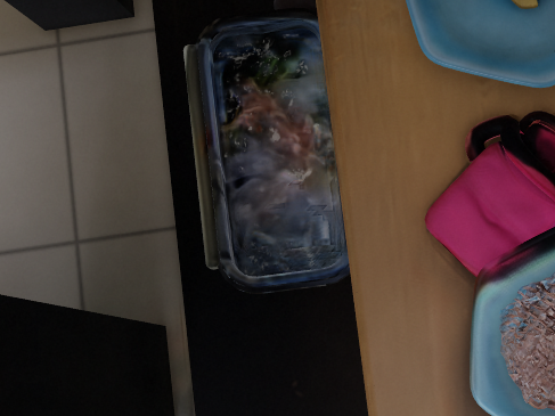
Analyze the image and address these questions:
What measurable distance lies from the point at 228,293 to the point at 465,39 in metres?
0.87

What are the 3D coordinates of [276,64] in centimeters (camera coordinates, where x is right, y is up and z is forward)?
(-0.1, 14.2, 133.4)

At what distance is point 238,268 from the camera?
4.285 ft

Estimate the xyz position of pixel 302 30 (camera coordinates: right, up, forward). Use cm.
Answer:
(2.5, 17.7, 134.0)

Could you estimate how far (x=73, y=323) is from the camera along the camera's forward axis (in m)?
1.59

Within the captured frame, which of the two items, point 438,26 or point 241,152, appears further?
point 241,152

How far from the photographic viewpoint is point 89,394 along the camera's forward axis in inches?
63.37

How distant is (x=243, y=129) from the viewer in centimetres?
132.2

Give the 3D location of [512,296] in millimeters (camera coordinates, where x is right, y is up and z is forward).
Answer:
(201, -76, 1140)

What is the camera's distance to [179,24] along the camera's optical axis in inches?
80.31

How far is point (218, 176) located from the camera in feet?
4.27

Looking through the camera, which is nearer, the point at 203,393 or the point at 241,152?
the point at 241,152

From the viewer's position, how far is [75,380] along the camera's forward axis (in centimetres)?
157.0

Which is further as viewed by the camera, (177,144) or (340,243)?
(177,144)

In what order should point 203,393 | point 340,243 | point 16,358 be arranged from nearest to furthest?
point 340,243 < point 16,358 < point 203,393

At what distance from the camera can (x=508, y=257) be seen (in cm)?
113.1

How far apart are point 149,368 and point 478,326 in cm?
82.7

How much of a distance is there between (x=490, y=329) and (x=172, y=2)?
3.471ft

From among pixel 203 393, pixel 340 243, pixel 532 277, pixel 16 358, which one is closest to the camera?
pixel 532 277

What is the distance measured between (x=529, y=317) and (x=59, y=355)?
61.7 cm

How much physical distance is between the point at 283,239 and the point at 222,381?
2.345 feet

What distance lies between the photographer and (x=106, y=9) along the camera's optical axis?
201.1cm

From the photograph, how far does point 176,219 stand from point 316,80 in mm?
713
